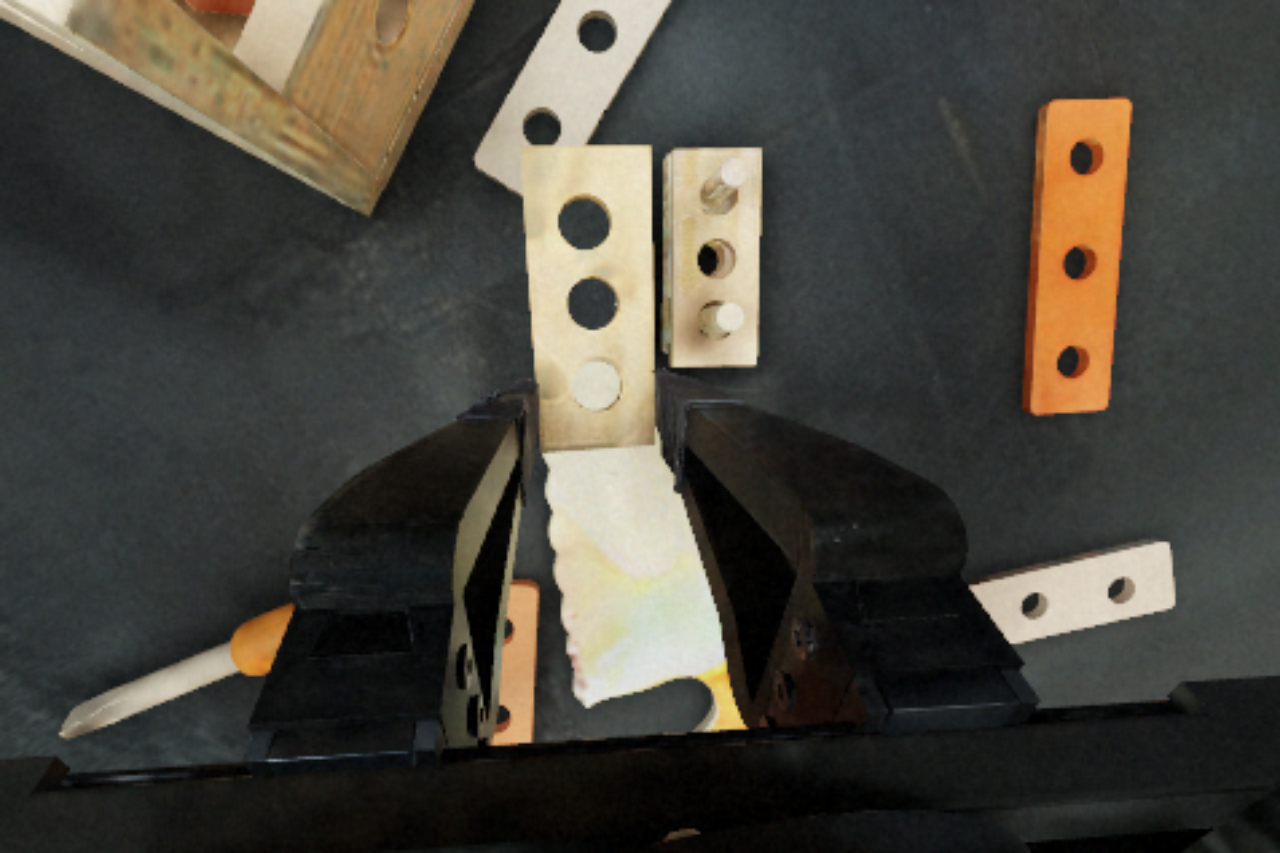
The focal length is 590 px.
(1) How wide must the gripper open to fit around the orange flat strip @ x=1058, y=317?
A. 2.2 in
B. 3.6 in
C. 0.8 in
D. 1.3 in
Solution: D
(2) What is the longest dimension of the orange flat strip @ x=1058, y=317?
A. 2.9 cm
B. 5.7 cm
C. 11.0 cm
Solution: C
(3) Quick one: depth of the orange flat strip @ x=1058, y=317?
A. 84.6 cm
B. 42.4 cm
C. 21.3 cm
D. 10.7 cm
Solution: C
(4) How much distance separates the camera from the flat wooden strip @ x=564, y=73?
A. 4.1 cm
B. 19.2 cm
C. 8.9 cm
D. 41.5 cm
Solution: B
